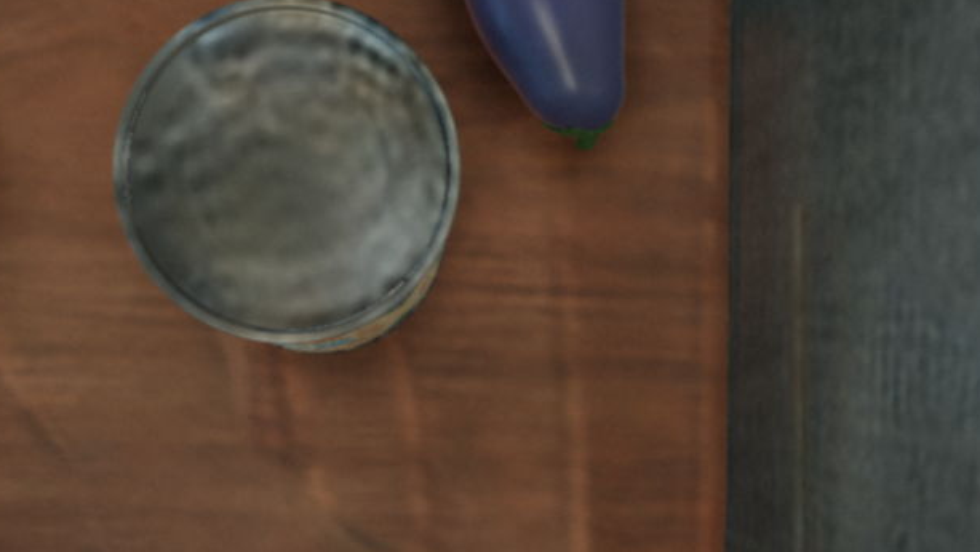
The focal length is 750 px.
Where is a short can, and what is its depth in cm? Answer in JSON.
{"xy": [235, 207], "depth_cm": 14.2}
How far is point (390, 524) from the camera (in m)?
0.195
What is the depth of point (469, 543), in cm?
19.5
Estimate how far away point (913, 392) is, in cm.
18.5
